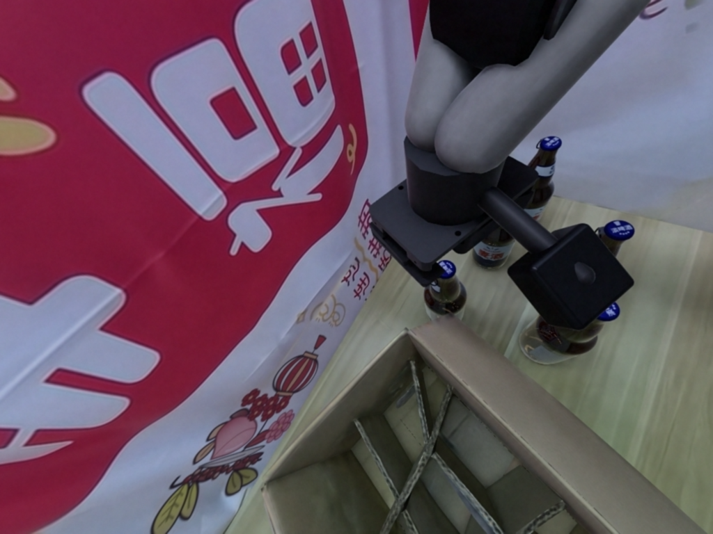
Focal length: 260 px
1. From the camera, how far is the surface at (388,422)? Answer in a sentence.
The distance from the camera to the surface at (388,422) is 0.480 m.
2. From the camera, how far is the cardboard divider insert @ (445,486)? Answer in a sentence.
The distance from the camera to the cardboard divider insert @ (445,486) is 0.416 m.
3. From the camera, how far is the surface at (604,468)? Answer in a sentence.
The distance from the camera to the surface at (604,468) is 0.224 m.
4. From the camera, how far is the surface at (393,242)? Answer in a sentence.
The distance from the camera to the surface at (393,242) is 0.202 m.
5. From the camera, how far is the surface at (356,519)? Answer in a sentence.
The distance from the camera to the surface at (356,519) is 0.338 m.
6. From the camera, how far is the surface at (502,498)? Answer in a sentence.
The distance from the camera to the surface at (502,498) is 0.339 m.
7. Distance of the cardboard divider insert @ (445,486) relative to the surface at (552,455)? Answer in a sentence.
Going straight from the surface at (552,455) to the cardboard divider insert @ (445,486) covers 0.283 m.
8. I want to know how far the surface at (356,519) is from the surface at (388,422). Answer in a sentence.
The straight-line distance between the surface at (356,519) and the surface at (388,422) is 0.159 m.
